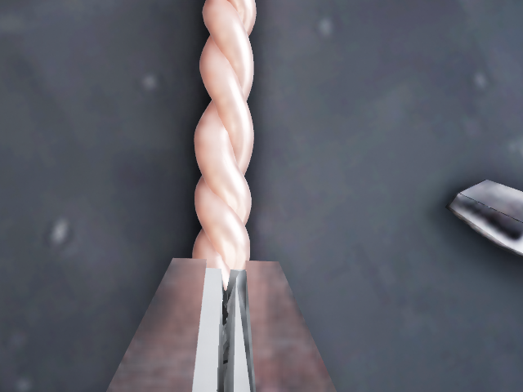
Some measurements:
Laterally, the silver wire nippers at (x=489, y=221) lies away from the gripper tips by 0.055 m right.
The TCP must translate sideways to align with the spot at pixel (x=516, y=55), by 0.066 m right.
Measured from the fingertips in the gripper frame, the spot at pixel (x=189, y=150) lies 0.007 m left, 0.015 m up and 0.049 m forward.
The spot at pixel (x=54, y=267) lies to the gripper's left.
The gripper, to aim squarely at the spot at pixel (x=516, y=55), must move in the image up.
